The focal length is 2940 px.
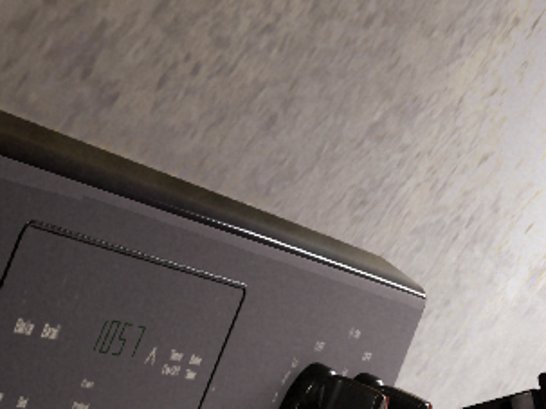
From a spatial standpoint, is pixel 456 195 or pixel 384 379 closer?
pixel 384 379

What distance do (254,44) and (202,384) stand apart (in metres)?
0.189

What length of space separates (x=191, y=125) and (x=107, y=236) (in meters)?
0.268

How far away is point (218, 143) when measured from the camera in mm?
1340

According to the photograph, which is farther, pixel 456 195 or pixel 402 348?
pixel 456 195

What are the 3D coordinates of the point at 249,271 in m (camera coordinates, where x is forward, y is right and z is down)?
(1.183, -0.009, 0.027)

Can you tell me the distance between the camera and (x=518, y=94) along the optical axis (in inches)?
65.68

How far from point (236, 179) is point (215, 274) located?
0.240 metres

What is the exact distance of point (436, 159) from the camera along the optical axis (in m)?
1.619

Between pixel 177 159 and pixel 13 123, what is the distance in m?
0.331

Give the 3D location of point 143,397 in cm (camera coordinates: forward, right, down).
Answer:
(112.7, -5.0, 7.4)

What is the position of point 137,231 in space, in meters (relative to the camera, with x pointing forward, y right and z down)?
(1.062, -0.049, 0.010)

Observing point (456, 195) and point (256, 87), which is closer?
point (256, 87)

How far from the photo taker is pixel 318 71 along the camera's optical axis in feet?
4.551

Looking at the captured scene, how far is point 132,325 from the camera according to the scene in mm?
1090

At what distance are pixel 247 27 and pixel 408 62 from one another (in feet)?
0.698

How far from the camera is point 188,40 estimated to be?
124.1cm

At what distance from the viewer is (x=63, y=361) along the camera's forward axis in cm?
104.4

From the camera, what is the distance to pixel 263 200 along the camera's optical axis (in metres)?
1.434

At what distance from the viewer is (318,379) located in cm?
128.2

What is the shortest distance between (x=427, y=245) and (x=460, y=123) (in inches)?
4.49
